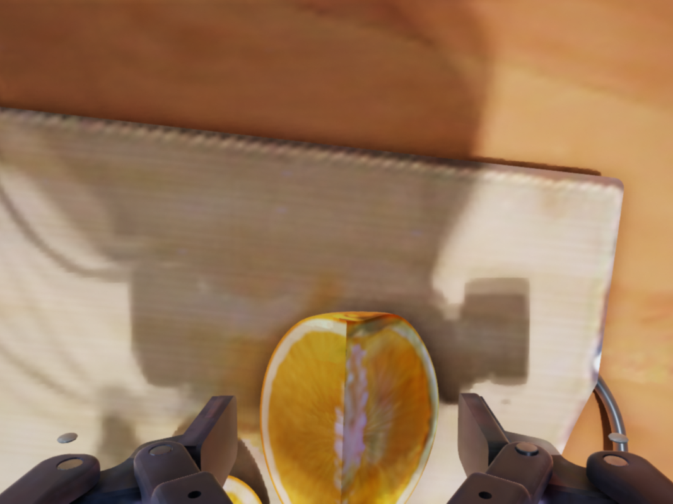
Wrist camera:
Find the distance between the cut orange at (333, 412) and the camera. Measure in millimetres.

153

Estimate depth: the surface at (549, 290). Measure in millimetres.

184

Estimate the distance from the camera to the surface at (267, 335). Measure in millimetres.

190

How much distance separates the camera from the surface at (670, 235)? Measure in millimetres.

196

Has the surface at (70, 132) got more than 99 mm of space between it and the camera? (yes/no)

Yes

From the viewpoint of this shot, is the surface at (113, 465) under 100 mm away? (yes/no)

No

